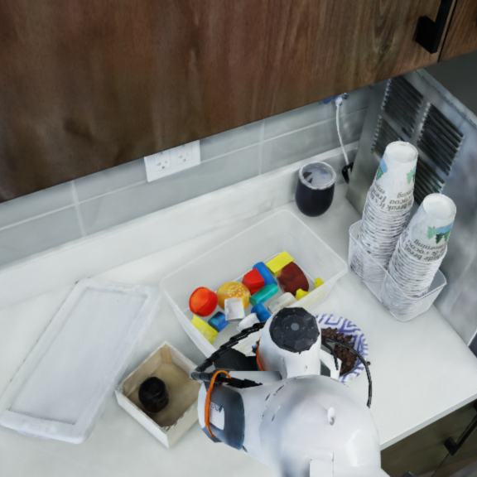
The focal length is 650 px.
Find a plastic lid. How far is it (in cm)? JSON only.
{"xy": [98, 344], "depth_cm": 122.2}
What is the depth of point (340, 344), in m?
0.986
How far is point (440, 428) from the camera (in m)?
1.358
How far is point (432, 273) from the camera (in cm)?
122.7
